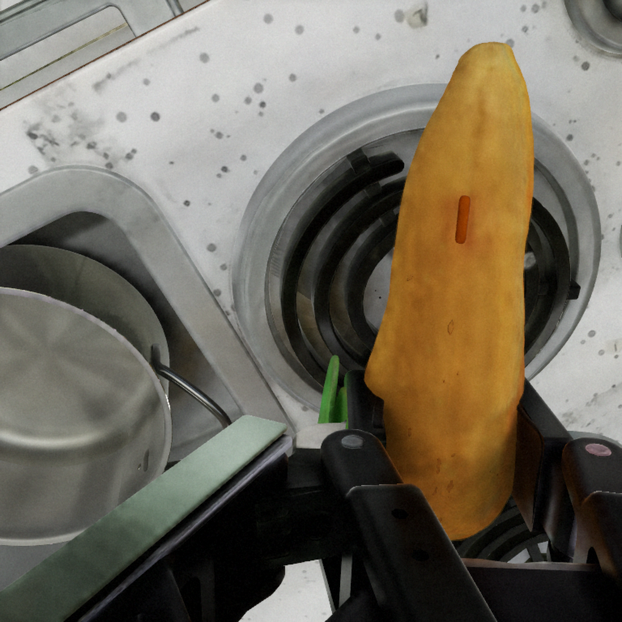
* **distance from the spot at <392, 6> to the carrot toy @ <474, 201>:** 9.9 cm
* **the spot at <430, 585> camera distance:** 8.1 cm
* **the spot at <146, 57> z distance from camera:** 19.9 cm
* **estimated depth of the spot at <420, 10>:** 20.1 cm
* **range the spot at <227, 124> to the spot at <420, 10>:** 6.9 cm
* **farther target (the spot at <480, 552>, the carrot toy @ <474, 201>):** the spot at <480, 552>
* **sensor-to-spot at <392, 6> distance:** 20.0 cm
